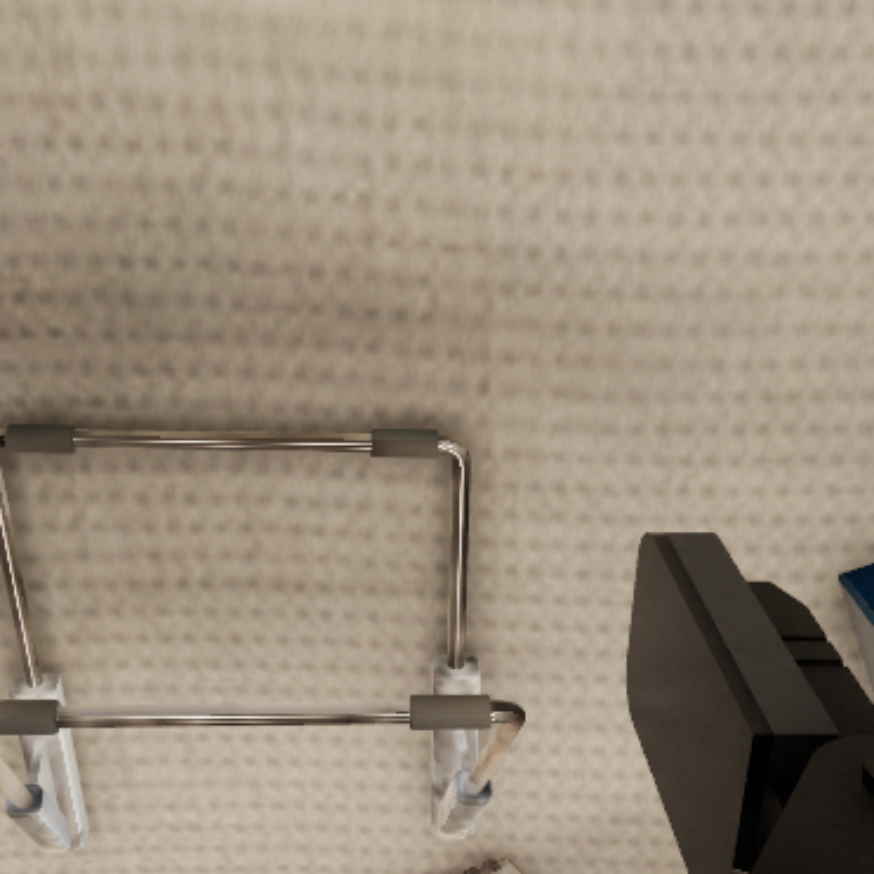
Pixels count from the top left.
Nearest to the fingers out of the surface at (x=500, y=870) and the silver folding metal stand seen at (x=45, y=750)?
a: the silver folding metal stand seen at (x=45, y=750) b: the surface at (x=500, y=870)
a

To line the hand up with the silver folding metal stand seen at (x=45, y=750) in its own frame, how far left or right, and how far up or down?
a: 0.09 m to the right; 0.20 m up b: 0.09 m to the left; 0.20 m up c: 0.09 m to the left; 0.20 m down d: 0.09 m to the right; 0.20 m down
c

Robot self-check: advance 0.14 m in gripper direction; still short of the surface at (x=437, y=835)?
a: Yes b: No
a

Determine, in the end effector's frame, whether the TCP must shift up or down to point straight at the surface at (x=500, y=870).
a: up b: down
b

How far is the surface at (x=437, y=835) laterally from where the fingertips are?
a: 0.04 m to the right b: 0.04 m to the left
a

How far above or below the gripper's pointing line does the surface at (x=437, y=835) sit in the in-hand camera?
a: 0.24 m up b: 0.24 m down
b

